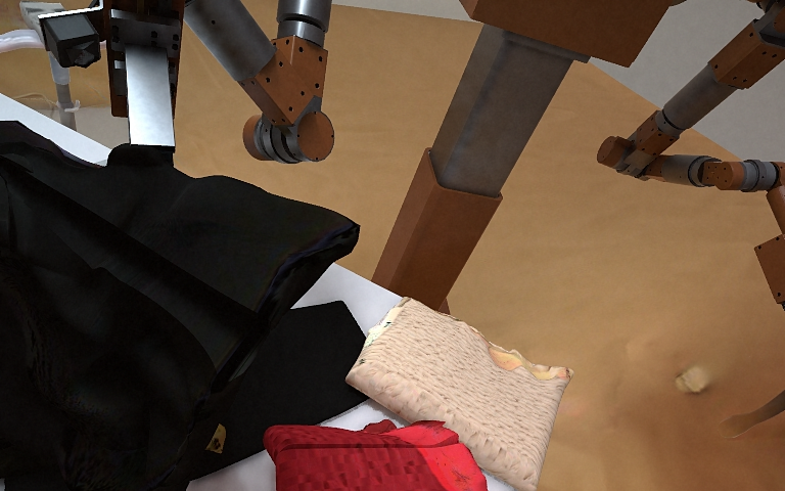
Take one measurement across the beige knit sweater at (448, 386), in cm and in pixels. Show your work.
Real size ≈ 31.7 cm
Endpoints: (363, 348), (551, 432)
Apparent size = sqrt((551 - 363)^2 + (432 - 348)^2) = 206 px
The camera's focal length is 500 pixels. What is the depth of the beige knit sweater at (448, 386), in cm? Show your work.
Depth = focal length * real size / apparent size = 500 * 31.7 / 206 = 76.9 cm
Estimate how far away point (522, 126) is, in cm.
83.1
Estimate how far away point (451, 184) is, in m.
0.899
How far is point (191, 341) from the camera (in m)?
0.292
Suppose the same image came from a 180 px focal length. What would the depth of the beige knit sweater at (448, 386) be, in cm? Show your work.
Depth = focal length * real size / apparent size = 180 * 31.7 / 206 = 27.7 cm
